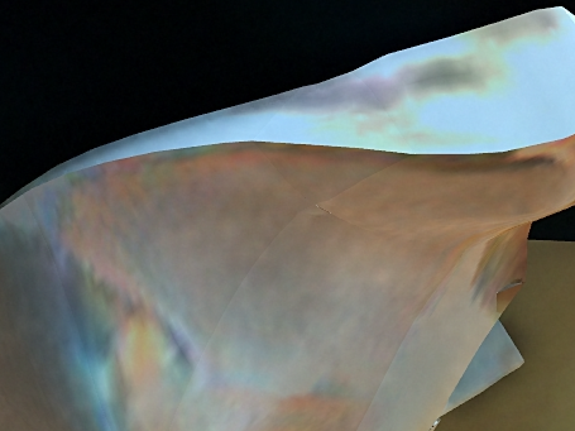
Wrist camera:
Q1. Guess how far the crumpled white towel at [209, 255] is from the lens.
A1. Approximately 241 mm.

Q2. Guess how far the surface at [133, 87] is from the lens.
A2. Approximately 254 mm.

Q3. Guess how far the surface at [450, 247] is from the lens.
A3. Approximately 250 mm.

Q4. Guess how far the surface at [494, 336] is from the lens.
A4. Approximately 380 mm.

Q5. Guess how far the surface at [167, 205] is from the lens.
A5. Approximately 242 mm.

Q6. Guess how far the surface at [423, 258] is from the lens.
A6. Approximately 249 mm.

